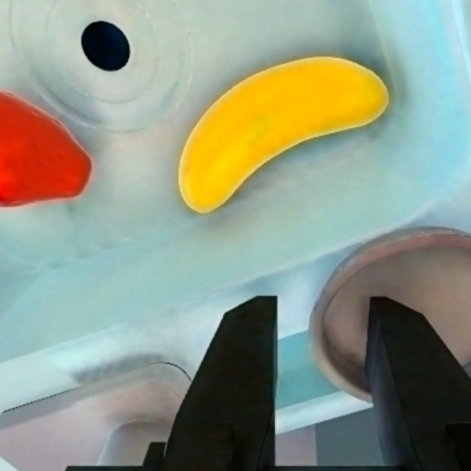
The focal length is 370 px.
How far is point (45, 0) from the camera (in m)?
0.135
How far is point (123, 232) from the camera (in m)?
0.174
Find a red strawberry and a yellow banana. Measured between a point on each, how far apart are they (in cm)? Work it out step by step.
Red strawberry: at (19, 148), depth ≈ 12.2 cm
Yellow banana: at (268, 107), depth ≈ 12.0 cm
Difference in the image plane ≈ 8.3 cm
Depth difference = 12.2 - 12.0 = 0.2 cm
Straight-line distance = √(difference in the image plane² + depth difference²) = √(8.3² + 0.2²) = 8.3 cm
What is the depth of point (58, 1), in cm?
13.6
